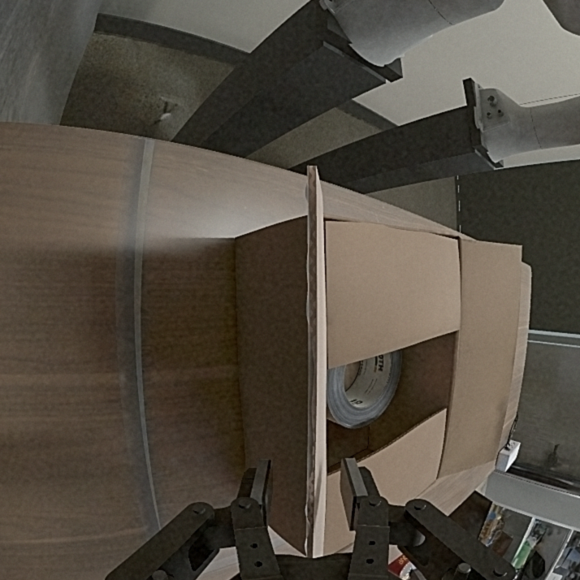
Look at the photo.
Question: Looking at the image, does pixel x=469, y=404 sit to the right of the end effector?
1: No
2: Yes
Answer: 2: Yes

Question: In this wrist-cam shot, is pixel x=96, y=467 on the left or the right side of the fingers?
1: right
2: left
Answer: 2: left

Question: Does the TCP fall short of pixel x=305, y=233 after 100 mm along its heading?
1: No
2: Yes
Answer: 1: No

Question: Tool tip moves 83 mm along its heading. Still short of pixel x=469, y=404 afterwards?
1: No
2: Yes
Answer: 2: Yes

Question: From the fingertips, how far forward (along the gripper axis) is pixel x=96, y=467?
1: 179 mm
2: 82 mm
Answer: 2: 82 mm

